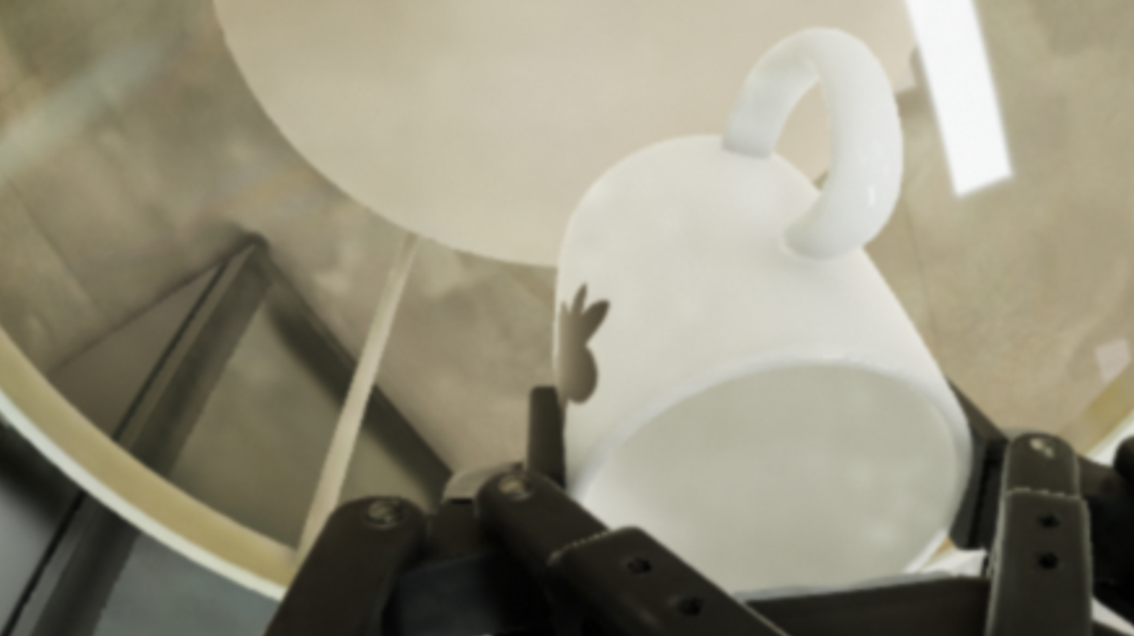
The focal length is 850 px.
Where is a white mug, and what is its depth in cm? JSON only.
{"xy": [810, 468], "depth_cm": 17.7}
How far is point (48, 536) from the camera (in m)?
0.498
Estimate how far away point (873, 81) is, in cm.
12.0
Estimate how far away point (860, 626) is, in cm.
8.6
